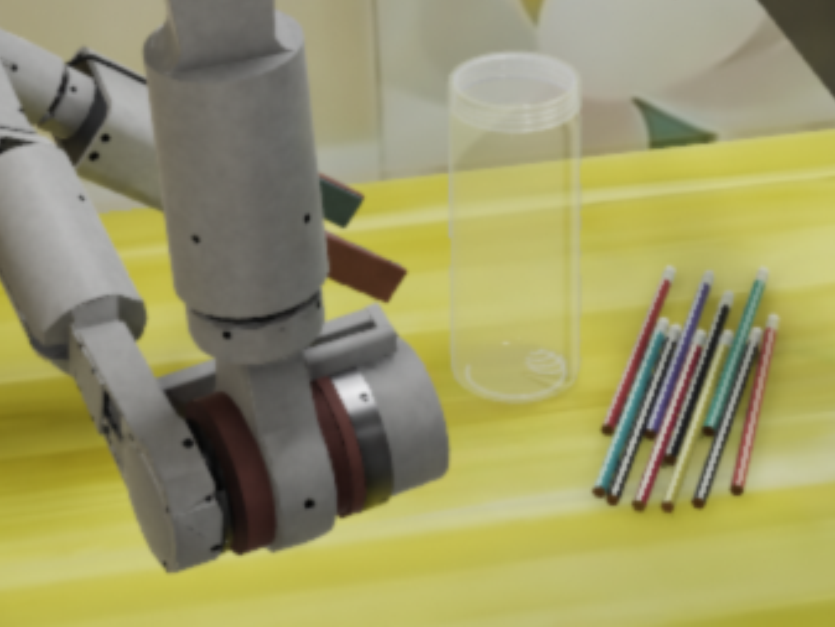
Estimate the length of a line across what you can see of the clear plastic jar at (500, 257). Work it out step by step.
Physical size: about 6.9 cm
Endpoints: (450, 257), (579, 257)
Size in pixels = 579 - 450 = 129 px
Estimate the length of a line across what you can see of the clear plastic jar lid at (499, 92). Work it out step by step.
Physical size: about 7.1 cm
Endpoints: (449, 92), (582, 92)
Size in pixels = 582 - 449 = 133 px
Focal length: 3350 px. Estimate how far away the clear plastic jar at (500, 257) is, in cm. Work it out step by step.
Depth = focal length * physical size / size in pixels = 3350 * 6.9 / 129 = 179.2 cm
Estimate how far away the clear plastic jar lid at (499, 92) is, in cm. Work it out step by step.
Depth = focal length * physical size / size in pixels = 3350 * 7.1 / 133 = 178.8 cm
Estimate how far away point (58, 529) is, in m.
1.71
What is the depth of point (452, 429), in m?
1.80
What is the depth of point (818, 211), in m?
2.02
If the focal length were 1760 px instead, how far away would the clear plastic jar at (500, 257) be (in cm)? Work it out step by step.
Depth = focal length * physical size / size in pixels = 1760 * 6.9 / 129 = 94.1 cm
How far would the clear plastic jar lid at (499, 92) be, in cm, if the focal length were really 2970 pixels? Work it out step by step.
Depth = focal length * physical size / size in pixels = 2970 * 7.1 / 133 = 158.5 cm
